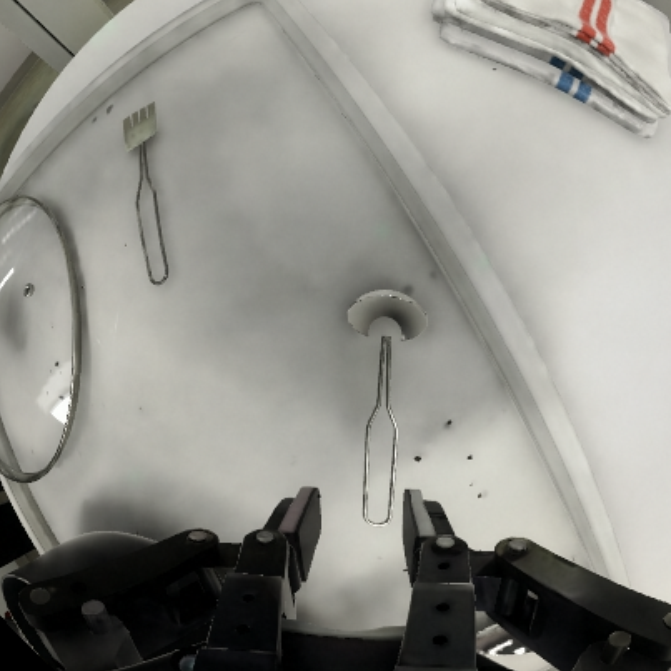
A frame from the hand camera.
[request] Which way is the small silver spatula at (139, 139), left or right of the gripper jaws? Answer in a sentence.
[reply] Aligning the TCP with the small silver spatula at (139, 139) requires a shift to the left.
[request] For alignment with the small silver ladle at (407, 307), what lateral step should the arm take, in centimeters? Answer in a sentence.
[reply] The lateral shift required before the jaws line up with the small silver ladle at (407, 307) is 2.0cm right.
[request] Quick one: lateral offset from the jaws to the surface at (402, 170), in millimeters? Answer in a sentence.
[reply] The side offset from the fingertips to the surface at (402, 170) works out to 18mm right.
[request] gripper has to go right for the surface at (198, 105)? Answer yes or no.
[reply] No.
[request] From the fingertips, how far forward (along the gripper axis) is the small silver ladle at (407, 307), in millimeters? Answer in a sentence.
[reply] Only counting the approach direction, the small silver ladle at (407, 307) is forward of the fingertip plane by 40mm.
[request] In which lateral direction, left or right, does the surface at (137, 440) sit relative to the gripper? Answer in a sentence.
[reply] Relative to my fingers, the surface at (137, 440) is on my left.
